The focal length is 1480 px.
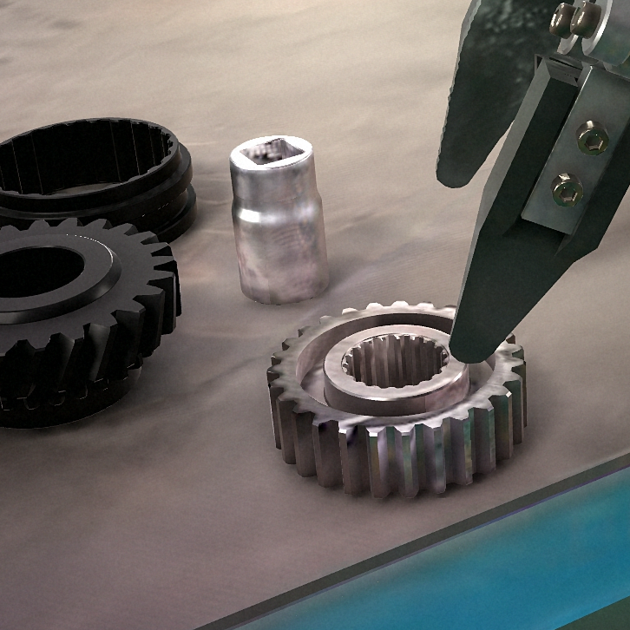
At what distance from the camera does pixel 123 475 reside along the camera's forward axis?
0.328 m

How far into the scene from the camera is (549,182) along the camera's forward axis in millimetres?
250

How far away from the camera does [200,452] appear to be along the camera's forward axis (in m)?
0.333

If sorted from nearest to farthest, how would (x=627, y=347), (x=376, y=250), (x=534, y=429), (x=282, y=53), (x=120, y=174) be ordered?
1. (x=534, y=429)
2. (x=627, y=347)
3. (x=376, y=250)
4. (x=120, y=174)
5. (x=282, y=53)

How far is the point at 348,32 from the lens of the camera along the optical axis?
0.586 m

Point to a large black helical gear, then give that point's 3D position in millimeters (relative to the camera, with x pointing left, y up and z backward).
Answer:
(70, 332), at (54, -4, -329)

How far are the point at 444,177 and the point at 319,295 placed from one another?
6.2 cm

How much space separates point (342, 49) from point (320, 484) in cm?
28.9

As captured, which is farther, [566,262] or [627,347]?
[627,347]

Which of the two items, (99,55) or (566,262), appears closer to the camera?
(566,262)

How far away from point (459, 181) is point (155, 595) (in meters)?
0.122

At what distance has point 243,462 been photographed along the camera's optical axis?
0.328m

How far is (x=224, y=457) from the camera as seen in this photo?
0.330 m

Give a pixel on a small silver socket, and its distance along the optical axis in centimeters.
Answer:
(291,236), 38.1 centimeters

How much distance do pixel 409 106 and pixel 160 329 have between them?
0.195 metres

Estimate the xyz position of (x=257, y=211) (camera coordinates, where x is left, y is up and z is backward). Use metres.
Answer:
(0.015, 0.027, -0.379)

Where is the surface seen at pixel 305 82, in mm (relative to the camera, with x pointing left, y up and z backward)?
(4, 85, -539)

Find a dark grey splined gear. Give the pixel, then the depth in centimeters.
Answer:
(368, 402), 31.4 centimeters

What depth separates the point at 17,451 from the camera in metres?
0.340

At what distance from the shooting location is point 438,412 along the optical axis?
30.7cm
